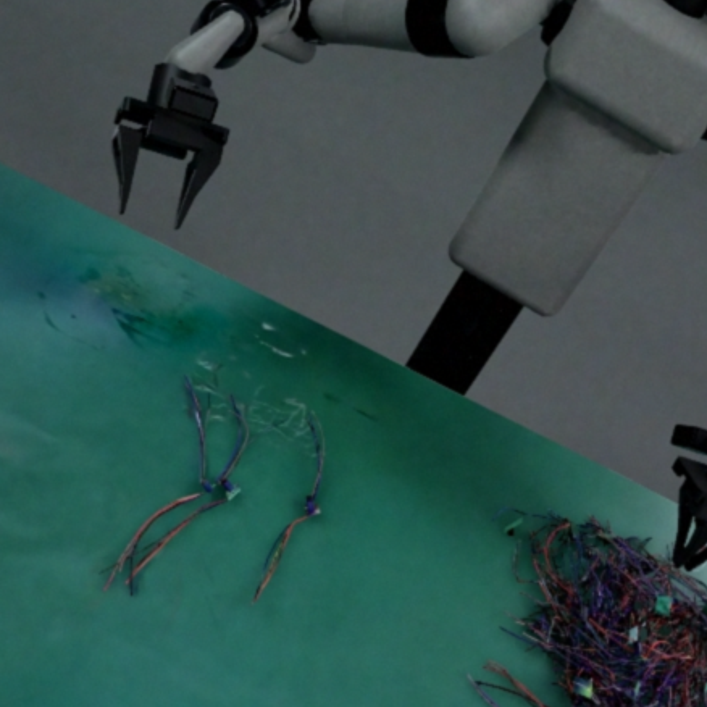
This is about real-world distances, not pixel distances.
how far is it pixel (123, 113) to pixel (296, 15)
~0.33 m.
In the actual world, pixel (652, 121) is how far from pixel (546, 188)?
~0.16 m.
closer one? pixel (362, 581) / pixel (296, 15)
Pixel (362, 581).
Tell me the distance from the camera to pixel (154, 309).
~1.26 m.
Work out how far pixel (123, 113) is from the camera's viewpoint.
~1.08 m.
